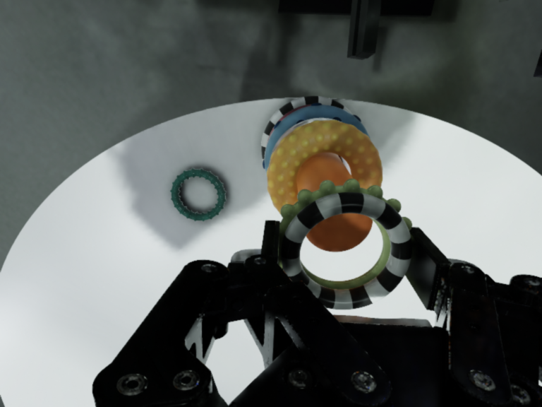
> Which is closest to the camera between the striped ring at x=382, y=210 and the dark green ring at x=195, y=173?
The striped ring.
> depth of the spot at x=478, y=15
117.8 centimetres.
> Which lies at the greater depth: the yellow ring at x=332, y=142 or the spot at x=317, y=75?
The spot at x=317, y=75.
> What's the distance to the spot at x=318, y=51 from the camera position?
123.5 centimetres.
> Could you estimate how far the spot at x=0, y=73 is from the camera?
129.8 centimetres.
> Between the spot at x=0, y=73 and the striped ring at x=382, y=210, how far is it?
168.4 centimetres.
> Of the spot at x=386, y=9 and the spot at x=211, y=264, which one is farther from the camera?
The spot at x=386, y=9.
